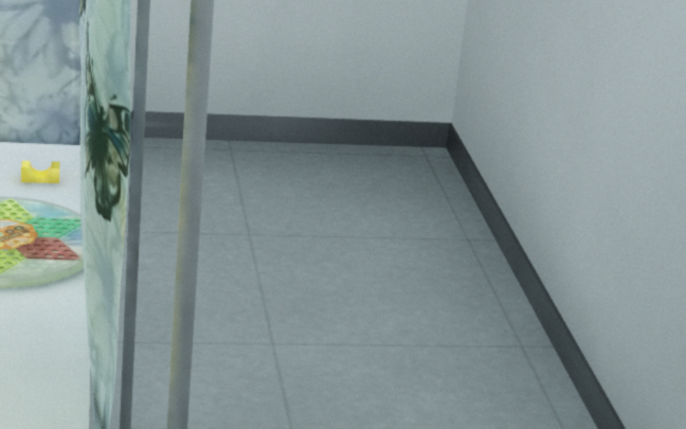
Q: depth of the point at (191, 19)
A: About 5.0 ft
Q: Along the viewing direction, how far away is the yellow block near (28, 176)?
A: About 8.4 ft
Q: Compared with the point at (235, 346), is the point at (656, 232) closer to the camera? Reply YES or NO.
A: YES
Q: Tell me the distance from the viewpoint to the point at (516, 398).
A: About 11.8 ft
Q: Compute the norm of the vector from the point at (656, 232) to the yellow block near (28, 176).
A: About 4.3 ft
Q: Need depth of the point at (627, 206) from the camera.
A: About 11.1 ft
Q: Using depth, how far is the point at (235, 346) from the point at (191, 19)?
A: About 7.3 ft
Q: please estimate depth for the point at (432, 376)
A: About 12.0 ft
